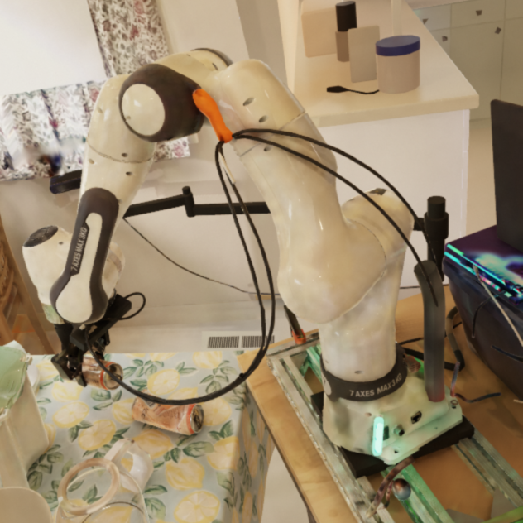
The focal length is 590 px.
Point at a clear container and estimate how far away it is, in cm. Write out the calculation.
Location: (84, 522)
Edges: (57, 493), (141, 493)
Span in pixels = 141 − 57 = 84 px
Physical span ≈ 13.6 cm
Depth = focal length × physical span ÷ span in pixels = 590 × 13.6 ÷ 84 = 95.5 cm
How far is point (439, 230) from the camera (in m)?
1.204
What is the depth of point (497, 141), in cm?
91.7
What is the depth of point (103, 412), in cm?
127.3
